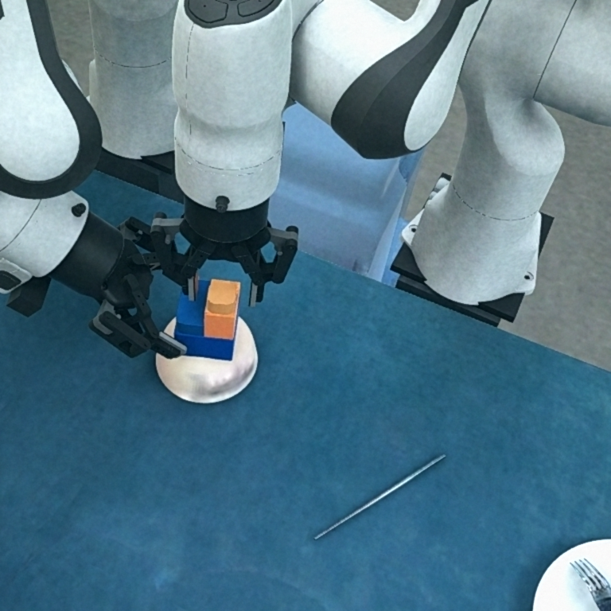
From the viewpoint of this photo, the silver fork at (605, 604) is 766 mm away.
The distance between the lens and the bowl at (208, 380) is 858 mm.
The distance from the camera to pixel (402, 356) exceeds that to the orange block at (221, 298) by 164 mm.
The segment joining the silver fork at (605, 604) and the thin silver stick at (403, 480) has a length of 226 mm.
